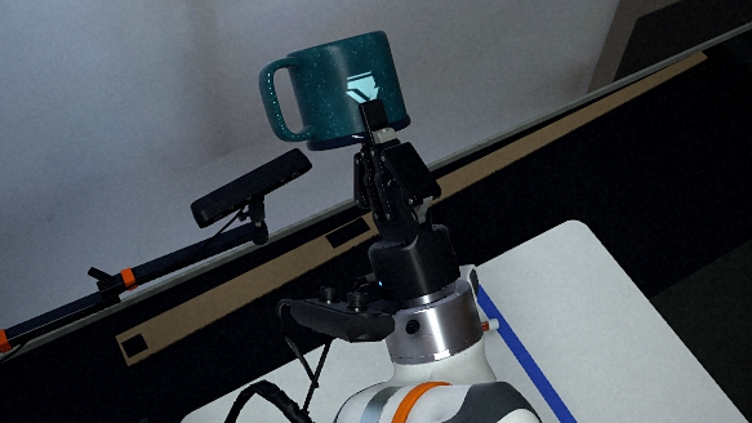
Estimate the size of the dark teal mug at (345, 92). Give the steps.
Physical span ≈ 12.3 cm
Opposite edges: (265, 112), (398, 79)
Apparent span = √((398 - 265)² + (112 - 79)²) = 137 px
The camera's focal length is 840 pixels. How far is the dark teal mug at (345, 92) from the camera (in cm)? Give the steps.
Depth = focal length · physical span / apparent span = 840 · 12.3 / 137 = 75.4 cm
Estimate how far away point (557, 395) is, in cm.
127.7
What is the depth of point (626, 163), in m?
2.533
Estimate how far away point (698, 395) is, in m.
1.299
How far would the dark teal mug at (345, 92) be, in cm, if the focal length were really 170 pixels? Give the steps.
Depth = focal length · physical span / apparent span = 170 · 12.3 / 137 = 15.3 cm
